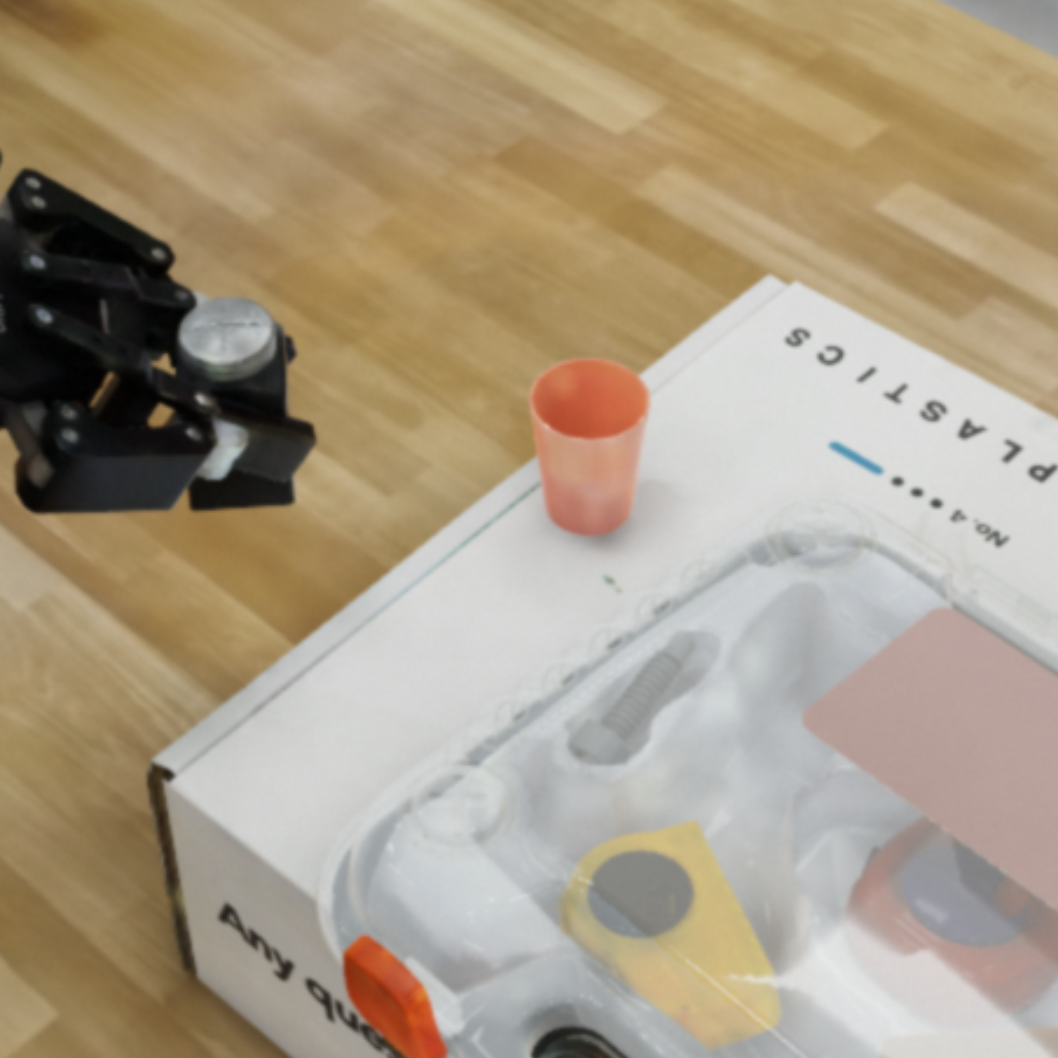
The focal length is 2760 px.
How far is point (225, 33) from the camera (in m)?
1.39
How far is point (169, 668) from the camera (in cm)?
107.4
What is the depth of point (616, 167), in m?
1.28
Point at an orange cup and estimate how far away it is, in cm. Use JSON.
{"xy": [581, 488], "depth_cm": 93.6}
